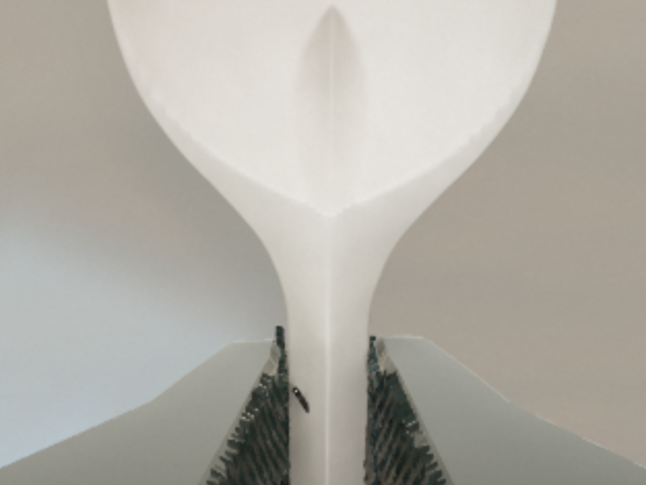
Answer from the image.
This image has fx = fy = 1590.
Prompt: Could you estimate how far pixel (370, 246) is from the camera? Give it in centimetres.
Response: 14.2

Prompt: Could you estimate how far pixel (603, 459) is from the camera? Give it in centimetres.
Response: 10.7

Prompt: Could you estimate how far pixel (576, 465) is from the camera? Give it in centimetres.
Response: 10.5

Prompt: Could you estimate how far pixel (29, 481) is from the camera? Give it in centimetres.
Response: 10.0

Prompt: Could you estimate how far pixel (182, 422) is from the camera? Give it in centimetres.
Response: 11.6

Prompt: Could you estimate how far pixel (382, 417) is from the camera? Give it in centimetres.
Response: 13.6

